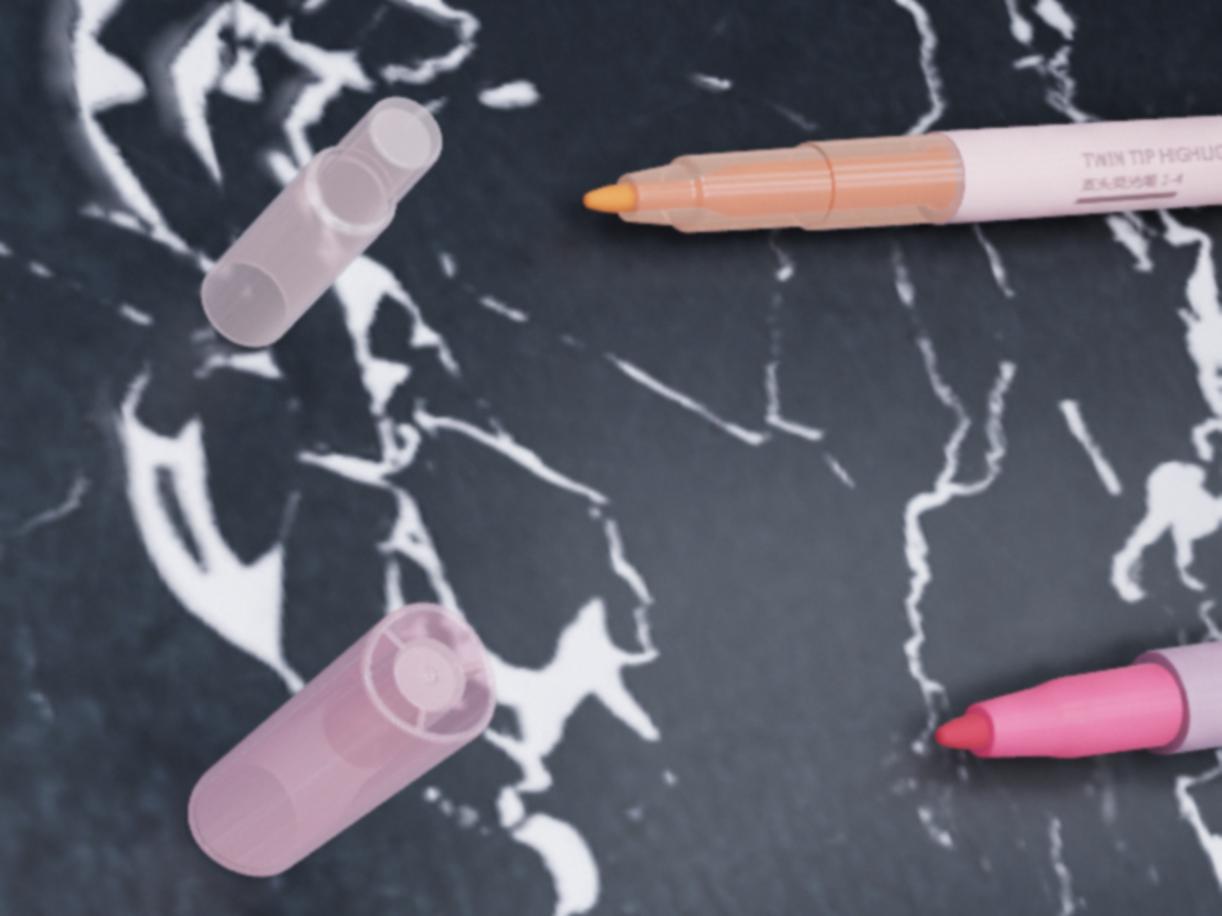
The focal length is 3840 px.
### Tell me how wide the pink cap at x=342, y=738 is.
~0.5 inches

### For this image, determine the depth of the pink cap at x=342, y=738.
~12.7 inches

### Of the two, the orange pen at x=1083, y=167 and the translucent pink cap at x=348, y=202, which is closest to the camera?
the translucent pink cap

